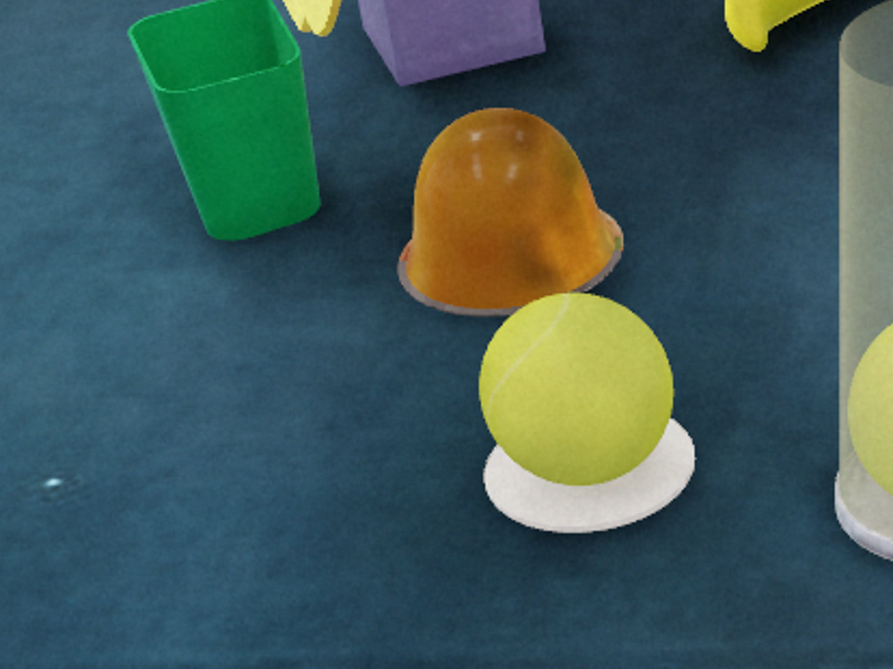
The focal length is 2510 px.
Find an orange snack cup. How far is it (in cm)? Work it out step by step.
Location: (512, 188)
Endpoints: (414, 195), (623, 242)
Apparent span = √((623 - 414)² + (242 - 195)²) = 214 px
Real span ≈ 8.6 cm
Depth = focal length × real span / apparent span = 2510 × 8.6 / 214 = 100.9 cm
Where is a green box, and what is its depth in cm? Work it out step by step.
Location: (249, 184)
Endpoints: (198, 4), (287, 226)
Apparent span = √((287 - 198)² + (226 - 4)²) = 239 px
Real span ≈ 10.2 cm
Depth = focal length × real span / apparent span = 2510 × 10.2 / 239 = 107.1 cm
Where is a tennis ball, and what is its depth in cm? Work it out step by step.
Location: (607, 378)
Endpoints: (479, 389), (672, 389)
Apparent span = 672 - 479 = 193 px
Real span ≈ 6.4 cm
Depth = focal length × real span / apparent span = 2510 × 6.4 / 193 = 83.2 cm
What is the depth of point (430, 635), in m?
0.794
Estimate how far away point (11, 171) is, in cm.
109.7
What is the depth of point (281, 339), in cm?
95.4
